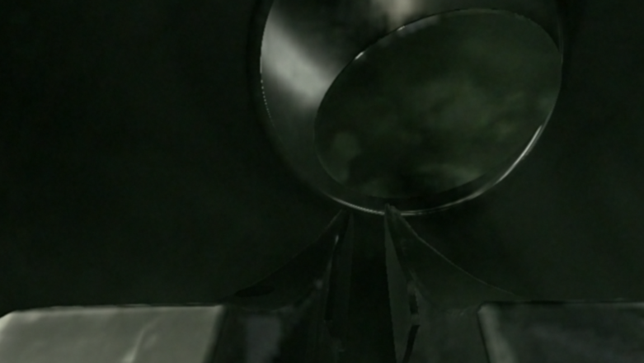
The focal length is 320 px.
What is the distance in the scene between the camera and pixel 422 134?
19.6 centimetres

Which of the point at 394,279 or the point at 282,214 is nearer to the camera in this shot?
the point at 394,279

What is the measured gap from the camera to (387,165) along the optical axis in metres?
0.218

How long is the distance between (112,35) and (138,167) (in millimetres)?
43

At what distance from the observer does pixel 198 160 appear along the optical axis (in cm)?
16.1

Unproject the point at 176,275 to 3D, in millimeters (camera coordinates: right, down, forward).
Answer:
(-52, 36, 134)

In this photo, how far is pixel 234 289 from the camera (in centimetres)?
15.5

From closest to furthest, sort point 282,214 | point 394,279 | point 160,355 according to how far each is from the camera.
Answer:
1. point 160,355
2. point 394,279
3. point 282,214

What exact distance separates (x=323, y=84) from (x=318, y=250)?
0.147 meters

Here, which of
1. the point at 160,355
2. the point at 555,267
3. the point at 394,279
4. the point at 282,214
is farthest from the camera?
the point at 282,214

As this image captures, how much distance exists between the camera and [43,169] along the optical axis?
0.091 metres

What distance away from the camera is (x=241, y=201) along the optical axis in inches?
7.34

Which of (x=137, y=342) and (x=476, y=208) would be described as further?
(x=476, y=208)

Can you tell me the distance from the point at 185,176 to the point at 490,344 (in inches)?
5.67

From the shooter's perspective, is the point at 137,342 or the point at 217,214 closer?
the point at 137,342

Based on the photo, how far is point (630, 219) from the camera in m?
0.125

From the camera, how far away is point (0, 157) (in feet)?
0.266

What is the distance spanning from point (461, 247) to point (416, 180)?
0.197 ft

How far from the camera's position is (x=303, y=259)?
3.49 inches

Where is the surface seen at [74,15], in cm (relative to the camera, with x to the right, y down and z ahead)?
(-5.3, -3.7, 8.5)

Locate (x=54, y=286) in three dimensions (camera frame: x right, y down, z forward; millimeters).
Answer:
(-65, 27, 96)

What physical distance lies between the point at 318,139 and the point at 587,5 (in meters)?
0.162

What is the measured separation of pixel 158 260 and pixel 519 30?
0.180 m
